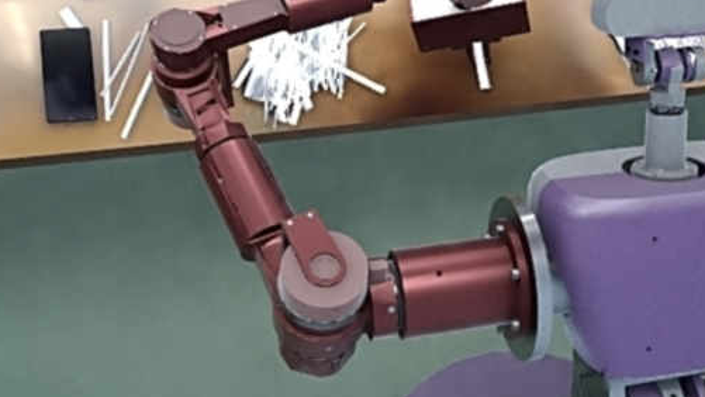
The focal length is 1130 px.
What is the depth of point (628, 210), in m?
1.116
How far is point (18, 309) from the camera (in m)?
2.163
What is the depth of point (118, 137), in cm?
155.7
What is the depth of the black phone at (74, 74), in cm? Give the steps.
Real size ≈ 6.9 cm
Endpoints: (42, 77), (94, 73)
Size in pixels = √((94 - 42)² + (77 - 73)²) = 52 px
Distance from the camera = focal length · real size / size in pixels = 1130 · 6.9 / 52 = 149.9 cm
